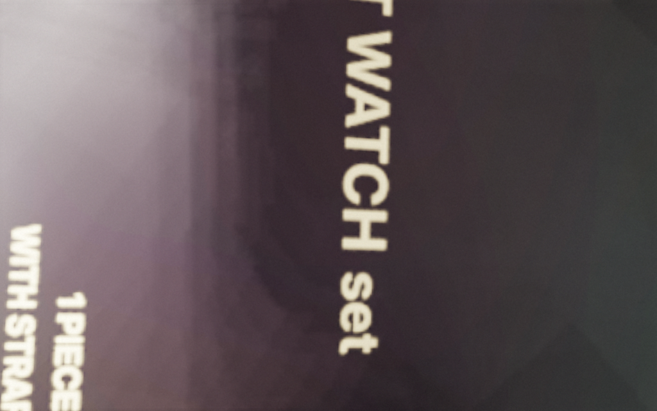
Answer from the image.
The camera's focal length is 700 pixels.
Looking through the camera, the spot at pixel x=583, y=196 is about 103 millimetres away.
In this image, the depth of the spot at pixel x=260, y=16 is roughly 93 millimetres.
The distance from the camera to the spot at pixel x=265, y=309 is 90 millimetres.
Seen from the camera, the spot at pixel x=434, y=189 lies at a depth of 97 millimetres.
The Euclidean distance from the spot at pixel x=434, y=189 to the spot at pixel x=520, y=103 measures 19 millimetres.
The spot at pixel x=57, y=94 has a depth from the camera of 86 millimetres.
